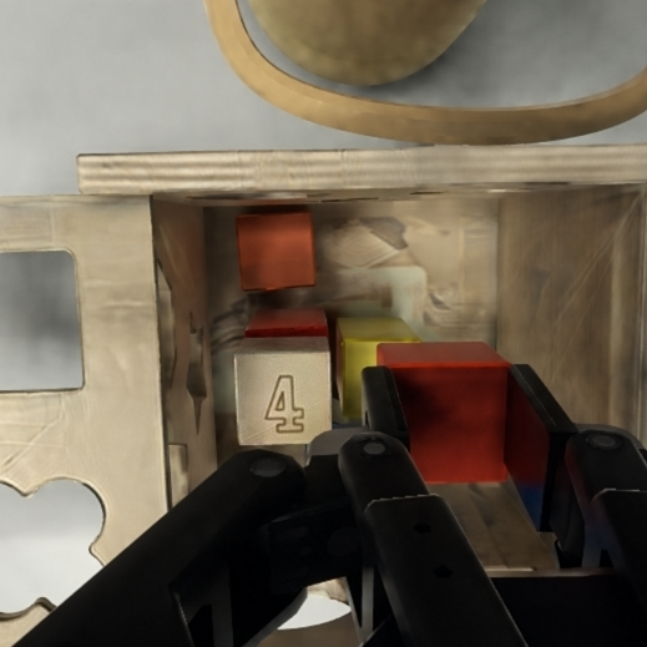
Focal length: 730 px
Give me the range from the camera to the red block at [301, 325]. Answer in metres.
About 0.253 m
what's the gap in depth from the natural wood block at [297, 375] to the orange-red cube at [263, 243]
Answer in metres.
About 0.051 m
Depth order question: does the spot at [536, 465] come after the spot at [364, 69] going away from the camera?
Nope
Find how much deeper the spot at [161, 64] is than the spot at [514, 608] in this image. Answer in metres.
About 0.205 m
